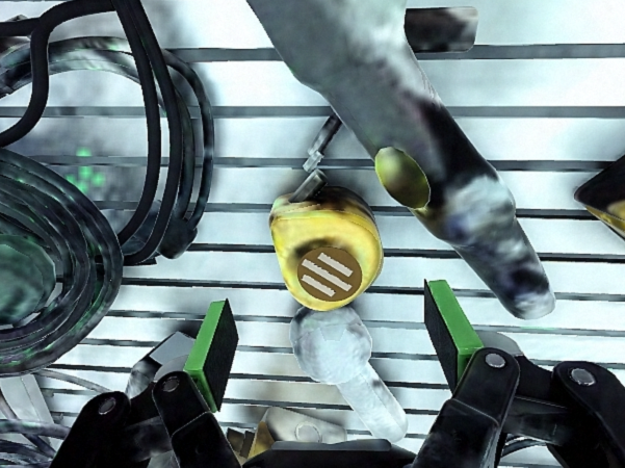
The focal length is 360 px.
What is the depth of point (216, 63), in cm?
19.4
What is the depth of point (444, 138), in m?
0.160
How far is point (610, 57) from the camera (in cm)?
18.1
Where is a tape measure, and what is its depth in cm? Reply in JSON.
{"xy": [336, 250], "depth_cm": 18.6}
